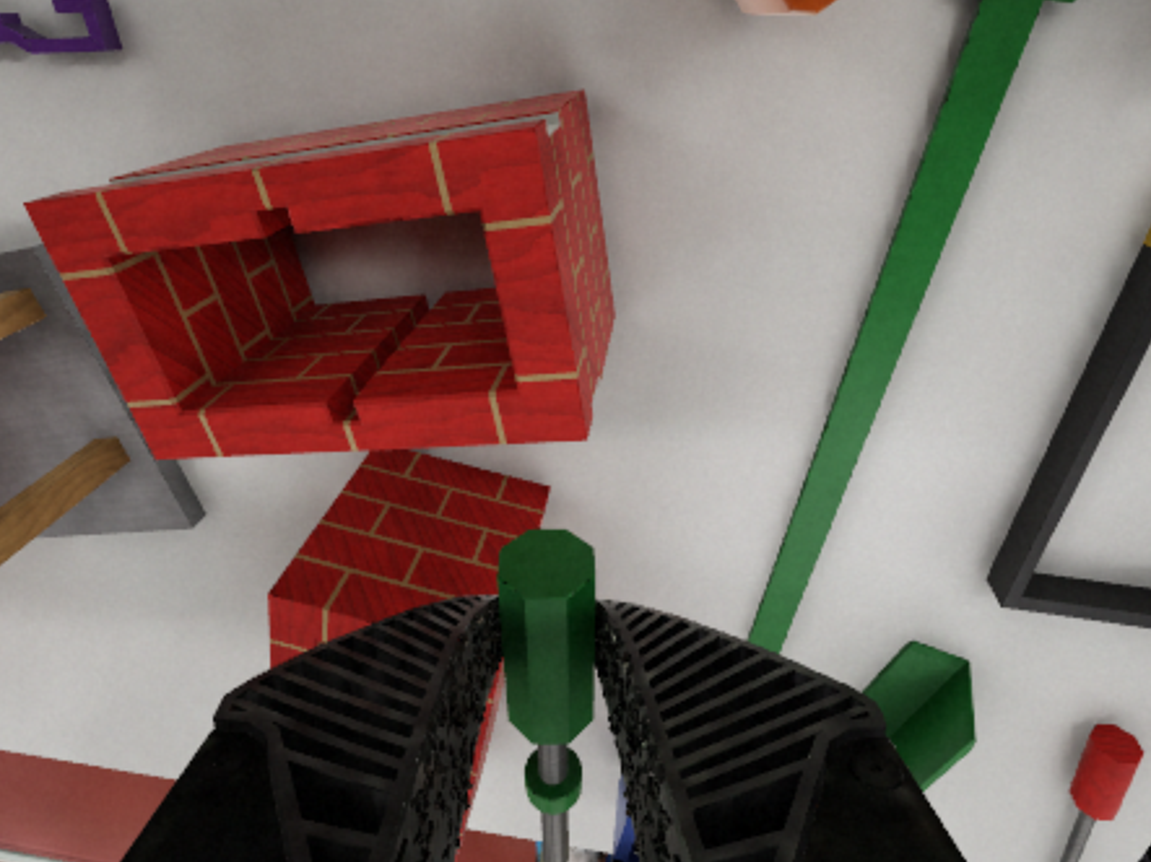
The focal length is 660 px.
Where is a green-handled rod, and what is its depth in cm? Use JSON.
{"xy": [536, 689], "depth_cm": 11.3}
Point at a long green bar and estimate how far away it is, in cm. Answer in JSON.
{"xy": [931, 216], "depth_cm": 18.8}
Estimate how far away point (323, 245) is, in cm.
22.9
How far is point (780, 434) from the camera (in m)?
0.235
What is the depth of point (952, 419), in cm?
22.2
